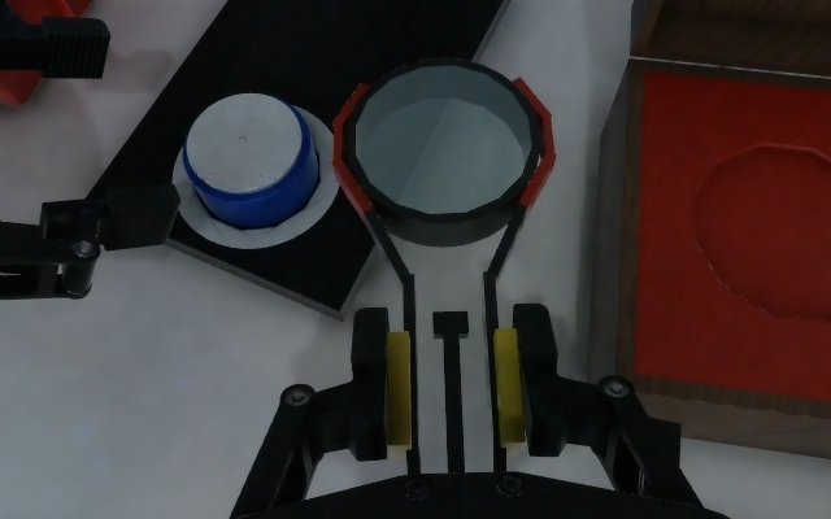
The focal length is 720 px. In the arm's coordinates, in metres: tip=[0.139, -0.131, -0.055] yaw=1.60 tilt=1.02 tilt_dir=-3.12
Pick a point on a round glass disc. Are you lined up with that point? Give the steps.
Round glass disc: pixel (473, 174)
Going straight down, the gripper lands at: (450, 352)
Offset right in the image ≈ 0.008 m
Offset up in the image ≈ 0.048 m
Image right, in the arm's axes = (cos(yaw), sin(yaw)) = (cos(1.60), sin(1.60)) = (-0.029, 1.000)
Image up, in the arm's axes = (-sin(yaw), cos(yaw)) = (-1.000, -0.029)
Move = offset right · image right + offset up · image up = 0.008 · (-0.029, 1.000) + 0.048 · (-1.000, -0.029) = (-0.048, 0.007) m
New position = tip + move = (0.139, -0.131) + (-0.048, 0.007) = (0.091, -0.124) m
Distance to move = √((-0.048)² + 0.007²) = 0.049 m
Lined up (within 0.02 m)? 0.049 ≥ 0.02, so no
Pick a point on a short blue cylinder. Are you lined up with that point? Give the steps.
Short blue cylinder: pixel (266, 158)
Going straight down, the gripper lands at: (450, 352)
Offset right in the image ≈ -0.058 m
Offset up in the image ≈ 0.078 m
Image right, in the arm's axes = (cos(yaw), sin(yaw)) = (cos(1.60), sin(1.60)) = (-0.029, 1.000)
Image up, in the arm's axes = (-sin(yaw), cos(yaw)) = (-1.000, -0.029)
Move = offset right · image right + offset up · image up = -0.058 · (-0.029, 1.000) + 0.078 · (-1.000, -0.029) = (-0.076, -0.060) m
New position = tip + move = (0.139, -0.131) + (-0.076, -0.060) = (0.063, -0.191) m
Distance to move = √((-0.076)² + (-0.060)²) = 0.097 m
Lined up (within 0.02 m)? 0.097 ≥ 0.02, so no
